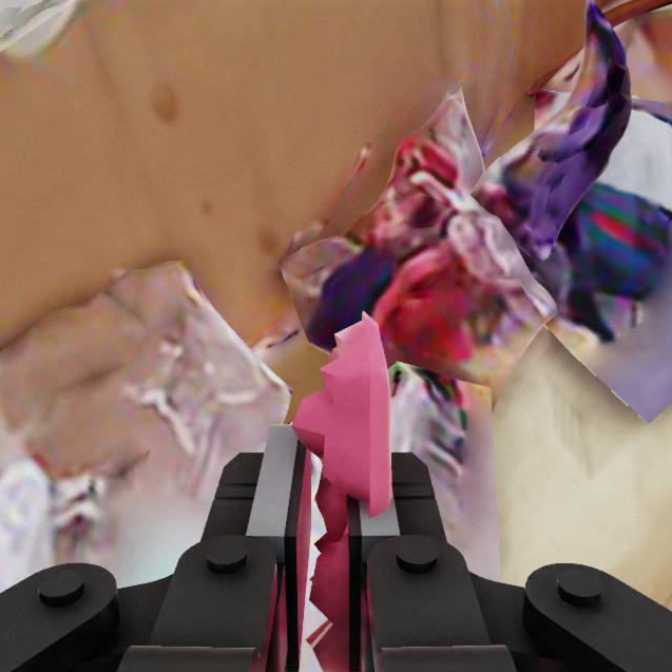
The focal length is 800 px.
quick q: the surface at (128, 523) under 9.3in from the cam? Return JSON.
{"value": false}
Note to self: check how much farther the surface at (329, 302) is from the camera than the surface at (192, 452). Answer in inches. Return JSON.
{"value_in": 2.8}
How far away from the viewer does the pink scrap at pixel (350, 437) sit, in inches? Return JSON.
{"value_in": 4.4}
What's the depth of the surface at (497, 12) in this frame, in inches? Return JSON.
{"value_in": 17.8}
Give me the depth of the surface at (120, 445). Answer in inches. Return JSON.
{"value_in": 13.1}
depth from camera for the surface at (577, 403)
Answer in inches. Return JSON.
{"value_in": 17.4}
